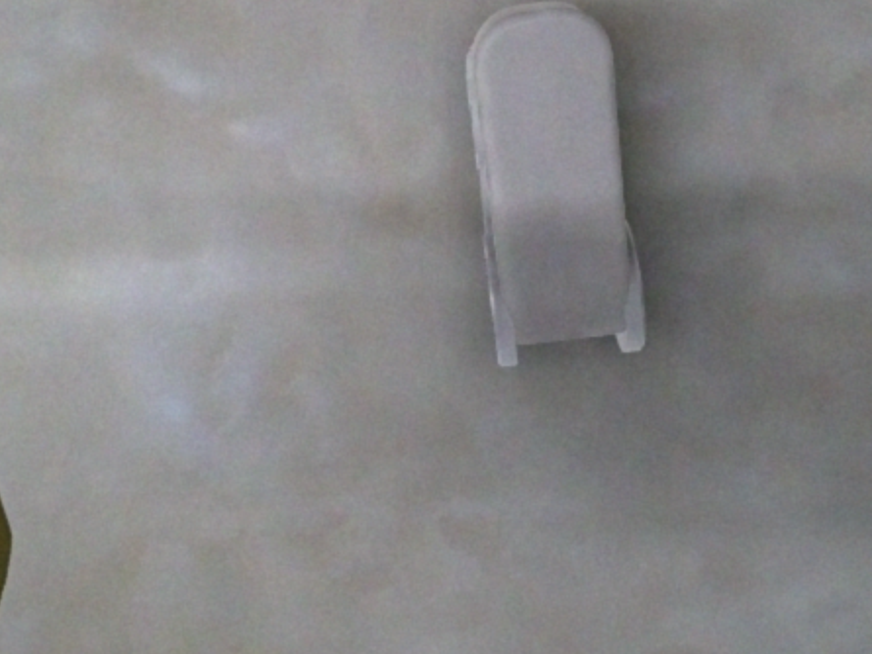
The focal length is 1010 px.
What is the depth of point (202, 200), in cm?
21.2
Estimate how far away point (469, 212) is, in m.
0.21
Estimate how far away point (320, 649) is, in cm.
21.5
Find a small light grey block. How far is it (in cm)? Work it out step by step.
Pixel: (551, 136)
Edges: (529, 3), (571, 338)
Apparent size = √((571 − 529)² + (338 − 3)²) = 338 px
True size ≈ 6.1 cm
Depth = focal length × true size / apparent size = 1010 × 6.1 / 338 = 18.2 cm
